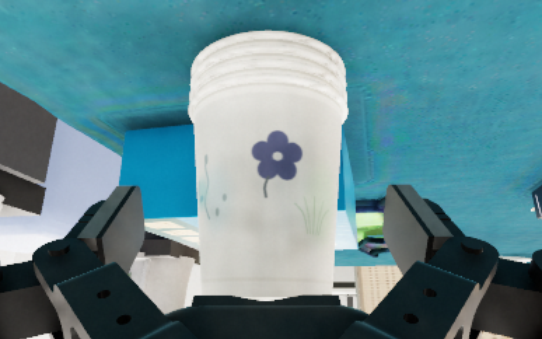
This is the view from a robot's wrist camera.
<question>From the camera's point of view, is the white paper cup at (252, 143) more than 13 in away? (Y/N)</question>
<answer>N</answer>
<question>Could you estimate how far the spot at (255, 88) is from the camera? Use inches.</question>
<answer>6.4 in</answer>
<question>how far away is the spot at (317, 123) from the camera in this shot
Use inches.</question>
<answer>6.6 in</answer>
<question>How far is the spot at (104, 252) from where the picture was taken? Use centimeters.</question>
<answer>11.2 cm</answer>
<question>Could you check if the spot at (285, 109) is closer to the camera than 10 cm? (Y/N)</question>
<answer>N</answer>
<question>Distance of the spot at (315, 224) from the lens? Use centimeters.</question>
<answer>15.9 cm</answer>
